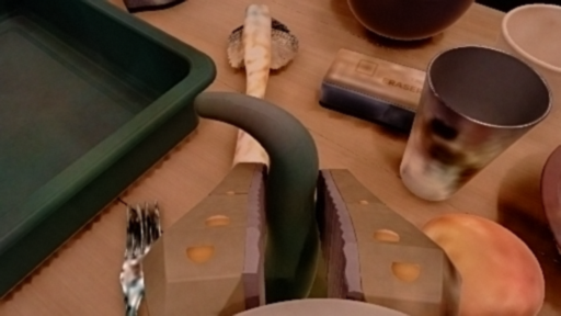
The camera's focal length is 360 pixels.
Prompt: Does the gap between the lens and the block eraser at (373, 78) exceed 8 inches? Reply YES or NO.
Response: YES.

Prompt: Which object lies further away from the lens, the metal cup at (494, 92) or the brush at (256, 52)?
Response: The brush.

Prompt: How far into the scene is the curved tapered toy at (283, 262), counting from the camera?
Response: 7.1 inches.

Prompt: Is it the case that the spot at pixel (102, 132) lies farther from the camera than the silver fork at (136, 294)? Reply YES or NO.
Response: YES.

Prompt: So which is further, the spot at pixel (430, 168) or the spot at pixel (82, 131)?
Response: The spot at pixel (82, 131).

